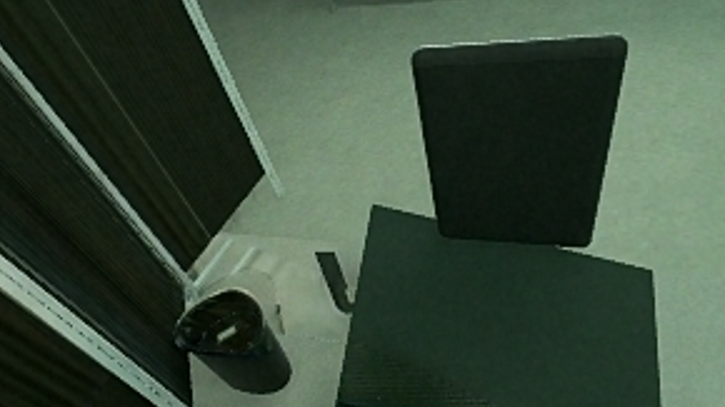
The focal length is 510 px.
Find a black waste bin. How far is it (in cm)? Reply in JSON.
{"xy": [226, 333], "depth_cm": 136.0}
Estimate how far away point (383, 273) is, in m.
1.057
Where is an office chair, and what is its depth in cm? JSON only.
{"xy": [521, 146], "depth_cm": 83.2}
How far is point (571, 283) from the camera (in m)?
0.939
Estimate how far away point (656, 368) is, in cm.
80.9
